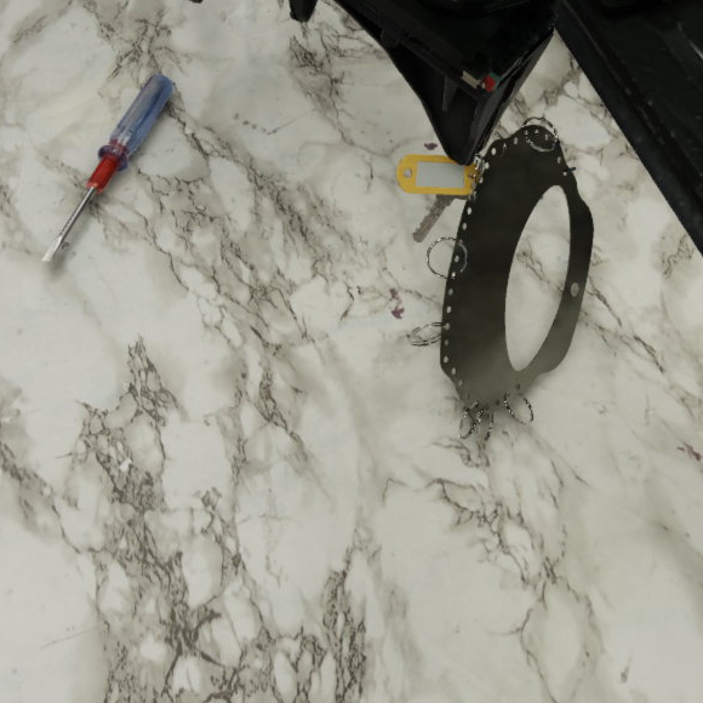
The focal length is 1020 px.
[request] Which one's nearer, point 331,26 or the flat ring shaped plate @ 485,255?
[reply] The flat ring shaped plate @ 485,255
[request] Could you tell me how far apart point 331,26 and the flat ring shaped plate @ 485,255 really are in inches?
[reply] Roughly 13.4 inches
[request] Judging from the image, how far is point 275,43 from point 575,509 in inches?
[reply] Roughly 18.0 inches
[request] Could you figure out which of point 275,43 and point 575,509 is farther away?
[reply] Point 275,43
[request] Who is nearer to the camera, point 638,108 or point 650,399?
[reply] Point 650,399
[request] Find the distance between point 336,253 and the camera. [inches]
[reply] Roughly 27.7 inches
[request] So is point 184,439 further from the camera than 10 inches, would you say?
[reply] Yes
